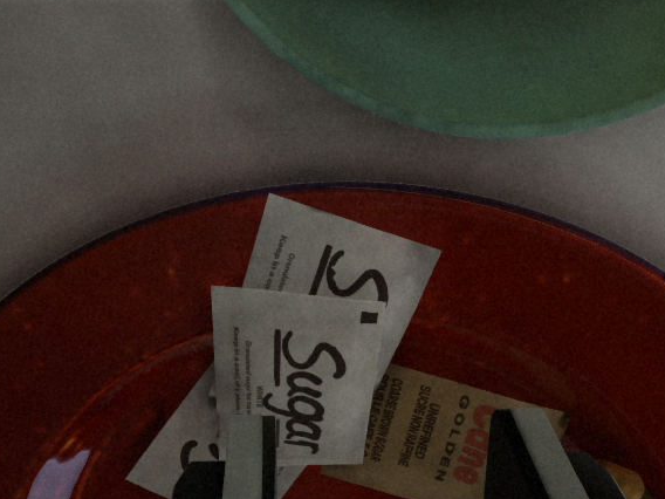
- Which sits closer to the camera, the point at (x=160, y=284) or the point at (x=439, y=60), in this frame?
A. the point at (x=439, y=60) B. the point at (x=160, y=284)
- A
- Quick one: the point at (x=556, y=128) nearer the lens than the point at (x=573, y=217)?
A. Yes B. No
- A
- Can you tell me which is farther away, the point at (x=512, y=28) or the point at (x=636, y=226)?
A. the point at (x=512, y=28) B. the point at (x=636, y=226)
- B
